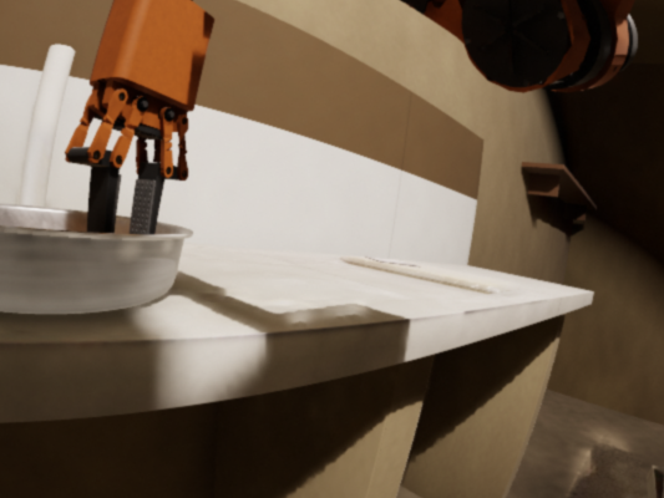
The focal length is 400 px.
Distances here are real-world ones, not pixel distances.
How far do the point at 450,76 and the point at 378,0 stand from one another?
448 mm

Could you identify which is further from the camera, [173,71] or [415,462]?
[415,462]

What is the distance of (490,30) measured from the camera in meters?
0.152

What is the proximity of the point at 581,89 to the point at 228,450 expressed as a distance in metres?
0.935

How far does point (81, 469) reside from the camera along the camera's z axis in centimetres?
63.6

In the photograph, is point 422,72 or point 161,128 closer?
point 161,128

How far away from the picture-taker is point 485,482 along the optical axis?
4.283 ft

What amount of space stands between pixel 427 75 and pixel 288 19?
597mm

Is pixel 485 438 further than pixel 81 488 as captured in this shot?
Yes

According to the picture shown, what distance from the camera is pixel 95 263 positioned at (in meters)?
0.201

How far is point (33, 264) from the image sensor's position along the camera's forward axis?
6.77 inches

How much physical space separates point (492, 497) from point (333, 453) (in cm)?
114.1

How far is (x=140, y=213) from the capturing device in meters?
0.271

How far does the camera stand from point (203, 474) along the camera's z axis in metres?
0.860

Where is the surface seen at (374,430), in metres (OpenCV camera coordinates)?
(0.063, 0.263, 0.533)

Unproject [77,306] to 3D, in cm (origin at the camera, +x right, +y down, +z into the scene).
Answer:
(-14.9, 3.3, 19.8)

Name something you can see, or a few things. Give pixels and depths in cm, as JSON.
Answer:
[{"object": "silver metal bowl", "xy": [0, 265], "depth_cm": 16.1}, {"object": "white upright tube", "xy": [37, 155], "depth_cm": 45.5}]

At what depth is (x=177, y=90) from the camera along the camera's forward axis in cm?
25.6
